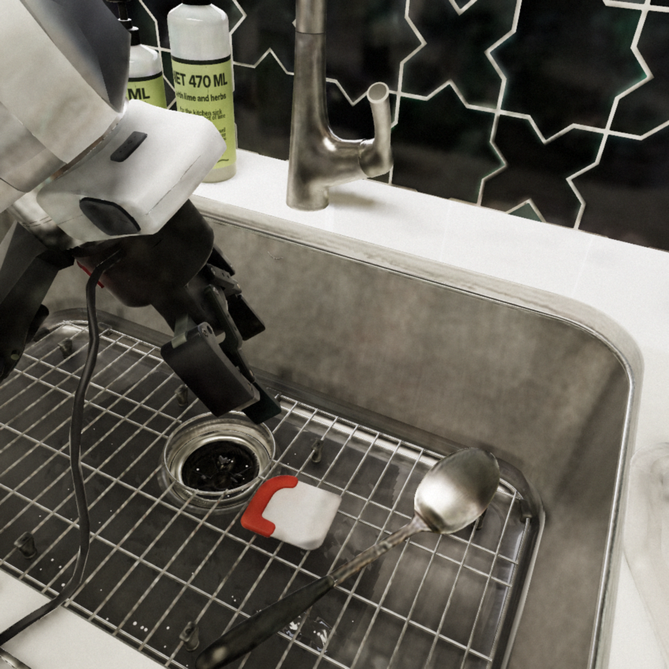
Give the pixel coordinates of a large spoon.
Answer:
[437,507]

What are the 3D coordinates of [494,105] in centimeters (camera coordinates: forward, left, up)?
(61.2, -16.2, 23.2)

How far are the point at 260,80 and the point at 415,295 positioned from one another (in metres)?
0.330

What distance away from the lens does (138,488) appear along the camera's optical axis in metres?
0.619

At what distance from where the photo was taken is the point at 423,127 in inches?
25.89

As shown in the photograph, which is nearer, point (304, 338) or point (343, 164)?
point (343, 164)

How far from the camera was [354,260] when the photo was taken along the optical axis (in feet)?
2.030

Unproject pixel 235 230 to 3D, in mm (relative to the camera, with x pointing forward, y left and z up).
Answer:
(668, 109, 114)

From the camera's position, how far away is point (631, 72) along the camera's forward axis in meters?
0.544

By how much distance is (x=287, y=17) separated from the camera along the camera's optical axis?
25.95 inches

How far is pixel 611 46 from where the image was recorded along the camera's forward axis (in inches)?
21.28

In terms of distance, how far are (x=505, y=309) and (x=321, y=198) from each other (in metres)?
0.228

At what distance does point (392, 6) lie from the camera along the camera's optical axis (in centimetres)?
60.5

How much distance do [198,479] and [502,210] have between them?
464 mm

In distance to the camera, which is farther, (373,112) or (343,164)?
(343,164)

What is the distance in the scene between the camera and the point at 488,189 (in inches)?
26.09

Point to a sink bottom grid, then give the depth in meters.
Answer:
(188, 640), 0.499 meters

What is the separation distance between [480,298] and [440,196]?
0.171 m

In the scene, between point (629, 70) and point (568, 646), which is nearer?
point (568, 646)
